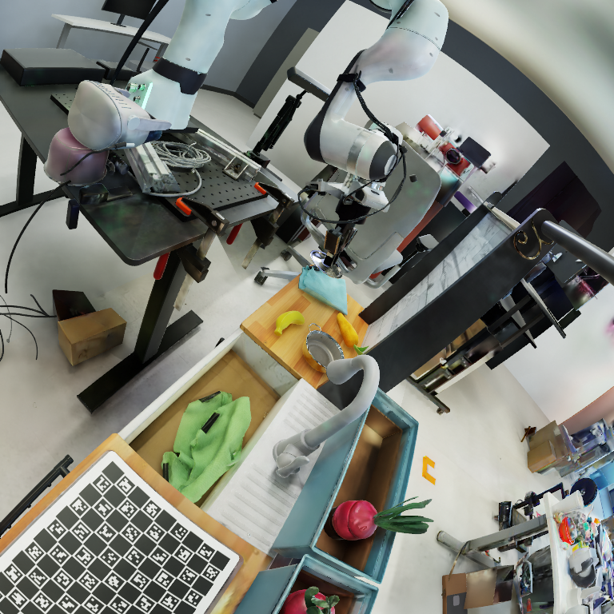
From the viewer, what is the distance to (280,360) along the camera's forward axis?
605 mm

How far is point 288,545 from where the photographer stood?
0.276 metres

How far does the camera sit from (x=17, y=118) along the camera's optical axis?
1.210ft

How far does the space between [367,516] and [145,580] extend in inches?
10.07

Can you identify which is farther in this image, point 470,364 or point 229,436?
point 470,364

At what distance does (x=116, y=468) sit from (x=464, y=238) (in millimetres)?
800

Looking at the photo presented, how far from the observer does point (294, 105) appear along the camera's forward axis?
738 millimetres

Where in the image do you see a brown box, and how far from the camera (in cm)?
[83, 339], 77.5 cm

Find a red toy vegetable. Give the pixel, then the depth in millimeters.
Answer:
[356,526], 276 millimeters

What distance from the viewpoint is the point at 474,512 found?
4.584 ft

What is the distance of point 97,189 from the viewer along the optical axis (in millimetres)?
380

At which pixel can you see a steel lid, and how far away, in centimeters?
[329, 271], 75.0 centimeters

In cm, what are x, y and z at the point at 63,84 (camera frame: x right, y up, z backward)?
(-73.0, 66.8, -55.5)

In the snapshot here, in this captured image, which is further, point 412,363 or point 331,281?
point 331,281

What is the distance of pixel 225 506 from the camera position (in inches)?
14.01

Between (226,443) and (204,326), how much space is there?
0.887 m

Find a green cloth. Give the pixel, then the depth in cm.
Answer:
[216, 436], 49.2 cm

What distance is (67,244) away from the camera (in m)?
1.069

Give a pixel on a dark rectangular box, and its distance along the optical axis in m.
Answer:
(70, 307), 0.819 m

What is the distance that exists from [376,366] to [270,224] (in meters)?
0.475

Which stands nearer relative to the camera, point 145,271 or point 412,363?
point 412,363

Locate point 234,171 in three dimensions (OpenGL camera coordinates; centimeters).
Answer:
(-17.4, 32.6, -68.8)
